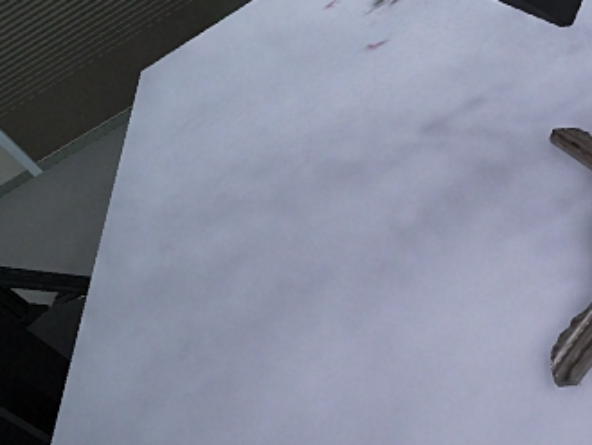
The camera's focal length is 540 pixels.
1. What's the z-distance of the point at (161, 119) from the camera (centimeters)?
32.9 cm
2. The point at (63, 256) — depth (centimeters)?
185.3 cm
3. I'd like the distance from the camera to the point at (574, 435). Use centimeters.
8.6 cm
